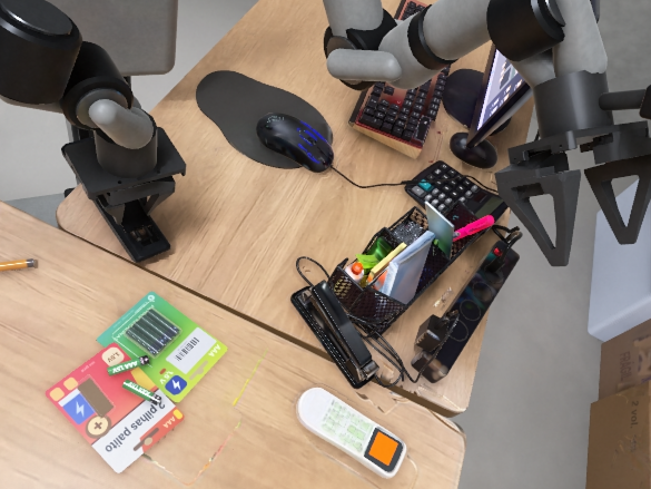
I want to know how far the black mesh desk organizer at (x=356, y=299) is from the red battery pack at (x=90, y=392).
about 0.33 m
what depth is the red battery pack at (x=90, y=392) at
about 0.57 m
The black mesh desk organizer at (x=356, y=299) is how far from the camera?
about 0.69 m
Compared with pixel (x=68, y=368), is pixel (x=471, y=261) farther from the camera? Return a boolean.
true
